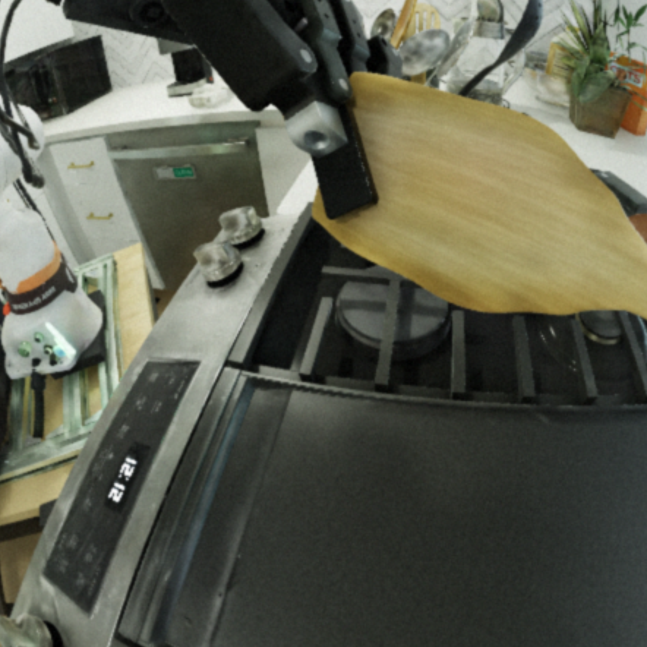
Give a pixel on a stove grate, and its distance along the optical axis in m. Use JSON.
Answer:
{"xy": [376, 277], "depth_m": 0.364}

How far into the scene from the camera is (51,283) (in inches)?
18.91

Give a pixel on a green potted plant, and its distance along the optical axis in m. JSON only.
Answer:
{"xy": [608, 98], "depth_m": 0.601}

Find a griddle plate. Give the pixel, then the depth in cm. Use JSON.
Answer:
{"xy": [395, 517], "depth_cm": 22.3}

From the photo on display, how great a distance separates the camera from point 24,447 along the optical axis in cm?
46.3

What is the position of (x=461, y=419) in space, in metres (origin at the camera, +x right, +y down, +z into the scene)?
(0.100, 0.073, 0.263)

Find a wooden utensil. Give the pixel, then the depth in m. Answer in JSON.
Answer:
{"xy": [457, 173], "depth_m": 0.102}

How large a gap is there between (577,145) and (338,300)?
691 mm

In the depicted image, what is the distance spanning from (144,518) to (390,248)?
26.8cm

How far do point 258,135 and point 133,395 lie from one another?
0.85 metres

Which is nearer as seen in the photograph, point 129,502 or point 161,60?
point 129,502

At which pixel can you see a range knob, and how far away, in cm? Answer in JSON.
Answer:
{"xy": [246, 224], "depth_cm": 46.3}

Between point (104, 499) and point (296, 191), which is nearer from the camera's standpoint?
point (104, 499)

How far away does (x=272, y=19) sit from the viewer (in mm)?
89

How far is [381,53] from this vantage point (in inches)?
5.84

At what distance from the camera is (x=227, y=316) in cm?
38.4

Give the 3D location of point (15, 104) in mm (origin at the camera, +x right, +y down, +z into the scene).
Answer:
(-266, -166, 207)

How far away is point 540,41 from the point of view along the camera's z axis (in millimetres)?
960

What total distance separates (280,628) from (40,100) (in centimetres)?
198.2

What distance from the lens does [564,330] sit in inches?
13.47

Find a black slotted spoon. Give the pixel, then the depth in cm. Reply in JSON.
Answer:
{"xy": [526, 32], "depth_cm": 27.3}

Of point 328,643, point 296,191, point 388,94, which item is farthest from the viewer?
point 296,191

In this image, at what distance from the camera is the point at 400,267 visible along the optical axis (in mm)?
123
